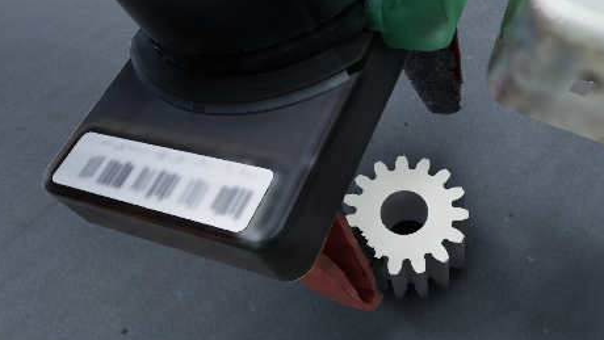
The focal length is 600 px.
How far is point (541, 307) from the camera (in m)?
0.199
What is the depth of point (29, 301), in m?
0.216
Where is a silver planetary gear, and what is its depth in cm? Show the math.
Pixel: (419, 260)
Endpoints: (378, 161), (448, 276)
Span in the image = sqrt((448 - 378)^2 + (276 - 161)^2) = 135 px
Actual span: about 4.4 cm
Distance from the camera = focal length * actual span / span in the image = 600 * 4.4 / 135 = 19.6 cm
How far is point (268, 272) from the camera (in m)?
0.089
